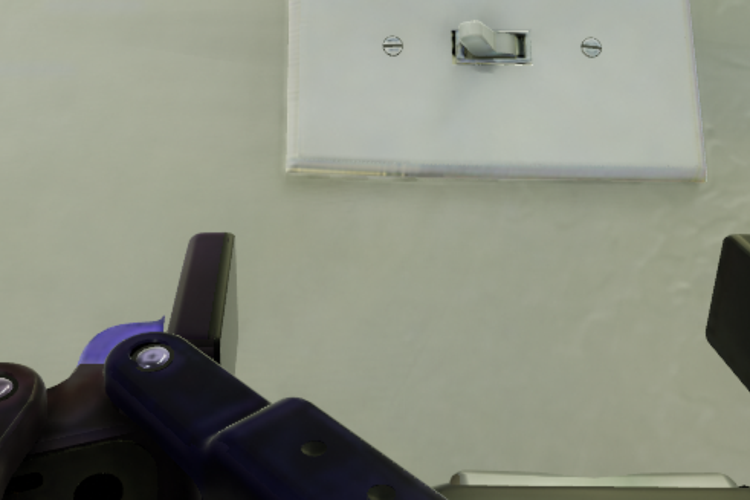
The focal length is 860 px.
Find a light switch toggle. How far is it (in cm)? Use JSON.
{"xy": [492, 46], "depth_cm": 25.9}
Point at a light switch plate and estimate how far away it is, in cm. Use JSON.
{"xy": [356, 16], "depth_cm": 26.2}
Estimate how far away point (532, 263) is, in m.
0.250
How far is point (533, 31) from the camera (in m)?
0.264
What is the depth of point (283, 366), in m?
0.240
